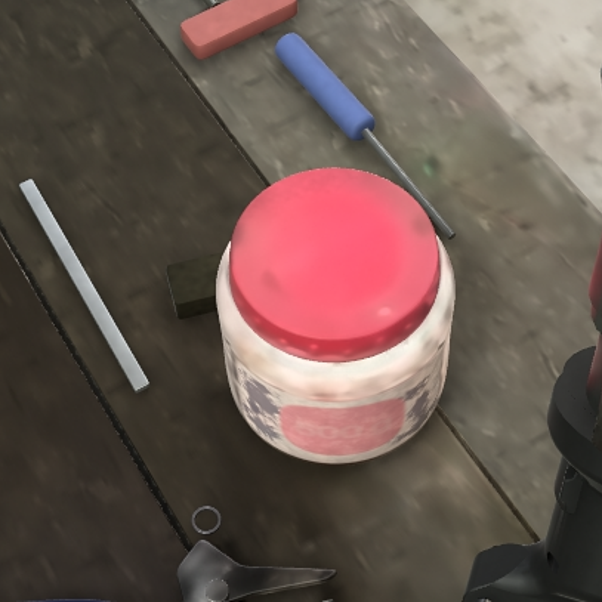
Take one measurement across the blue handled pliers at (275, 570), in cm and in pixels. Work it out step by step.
Physical size ≈ 7.8 cm
Endpoints: (177, 570), (335, 570)
Size in the image = 335 - 177 = 158 px
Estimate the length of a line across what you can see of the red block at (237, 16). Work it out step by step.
Physical size ≈ 2.8 cm
Endpoints: (230, 0), (248, 38)
Size in the image = √((248 - 230)² + (38 - 0)²) = 42 px
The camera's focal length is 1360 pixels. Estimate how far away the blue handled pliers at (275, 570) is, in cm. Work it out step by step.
Depth = focal length · physical size / size in the image = 1360 · 7.8 / 158 = 67.1 cm
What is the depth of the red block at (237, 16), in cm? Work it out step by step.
Depth = focal length · physical size / size in the image = 1360 · 2.8 / 42 = 90.7 cm
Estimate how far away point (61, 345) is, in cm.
75.7
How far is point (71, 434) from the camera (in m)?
0.726
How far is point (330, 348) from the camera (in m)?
0.611
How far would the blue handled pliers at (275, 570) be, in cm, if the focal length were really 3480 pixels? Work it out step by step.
Depth = focal length · physical size / size in the image = 3480 · 7.8 / 158 = 171.8 cm
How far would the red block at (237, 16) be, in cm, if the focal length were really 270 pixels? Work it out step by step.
Depth = focal length · physical size / size in the image = 270 · 2.8 / 42 = 18.0 cm
